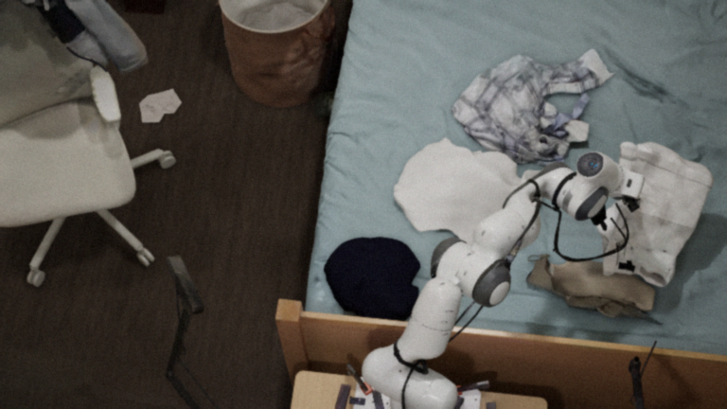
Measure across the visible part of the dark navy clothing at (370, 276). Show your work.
True size: about 25.5 cm
Endpoints: (324, 272), (412, 281)
Apparent size = sqrt((412 - 324)^2 + (281 - 272)^2) = 88 px
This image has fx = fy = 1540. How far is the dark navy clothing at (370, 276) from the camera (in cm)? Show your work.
Distance from the camera = focal length * true size / apparent size = 1540 * 25.5 / 88 = 446.2 cm
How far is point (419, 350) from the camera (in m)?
3.767
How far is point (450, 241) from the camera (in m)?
3.806
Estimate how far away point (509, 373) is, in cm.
442.4
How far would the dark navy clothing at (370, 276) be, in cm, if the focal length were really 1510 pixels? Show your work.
Distance from the camera = focal length * true size / apparent size = 1510 * 25.5 / 88 = 437.6 cm
